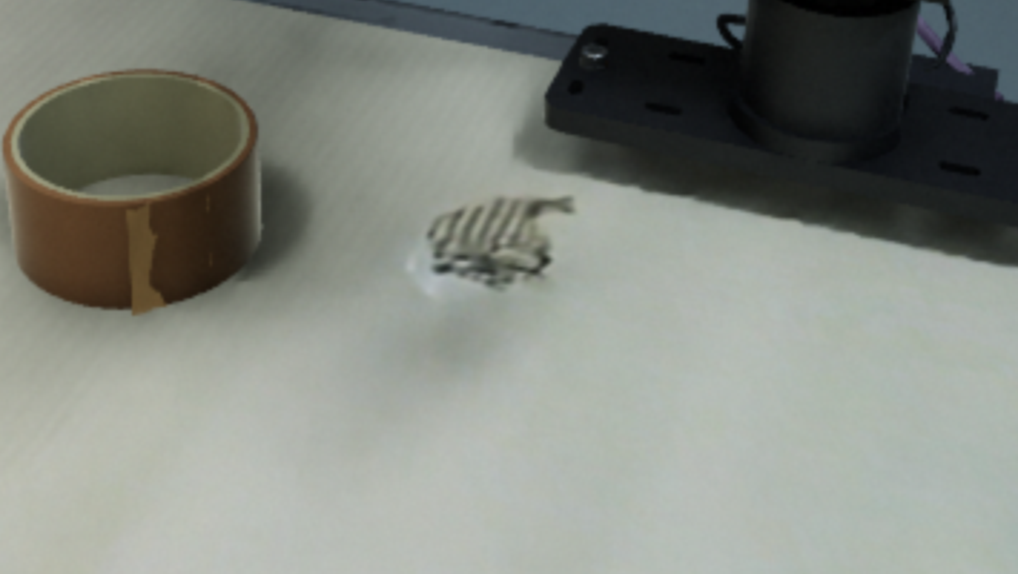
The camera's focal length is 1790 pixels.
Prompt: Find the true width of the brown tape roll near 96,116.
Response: 0.084 metres

